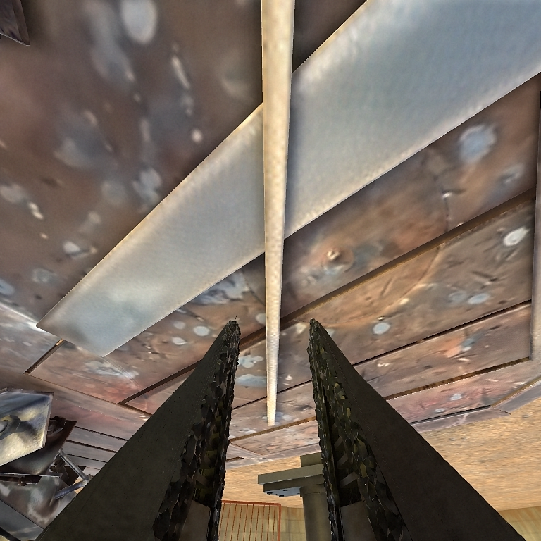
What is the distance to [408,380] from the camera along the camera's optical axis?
0.170 meters

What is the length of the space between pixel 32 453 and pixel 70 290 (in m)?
0.228

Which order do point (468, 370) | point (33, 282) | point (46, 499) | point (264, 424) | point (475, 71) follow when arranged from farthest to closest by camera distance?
point (46, 499)
point (264, 424)
point (468, 370)
point (33, 282)
point (475, 71)

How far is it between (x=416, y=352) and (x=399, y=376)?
0.034 metres

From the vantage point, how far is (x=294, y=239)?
9.3 centimetres

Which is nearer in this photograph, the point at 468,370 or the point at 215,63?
the point at 215,63

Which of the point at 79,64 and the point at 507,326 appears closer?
the point at 79,64

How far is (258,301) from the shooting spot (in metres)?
0.116

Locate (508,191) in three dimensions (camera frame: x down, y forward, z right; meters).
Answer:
(-0.032, 0.081, 0.095)

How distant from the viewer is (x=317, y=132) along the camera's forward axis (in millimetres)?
66

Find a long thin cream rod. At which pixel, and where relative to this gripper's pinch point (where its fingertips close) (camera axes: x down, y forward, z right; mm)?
(275,39), offset (-87, -53, 0)

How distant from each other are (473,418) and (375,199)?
278 mm

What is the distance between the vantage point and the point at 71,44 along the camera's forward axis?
5.8 cm

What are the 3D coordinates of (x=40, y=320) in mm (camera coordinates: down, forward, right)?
(30, 120, -135)

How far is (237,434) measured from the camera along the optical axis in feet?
0.830

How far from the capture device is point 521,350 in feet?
0.471

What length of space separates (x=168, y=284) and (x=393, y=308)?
126mm

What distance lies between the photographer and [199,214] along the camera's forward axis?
8.2 cm
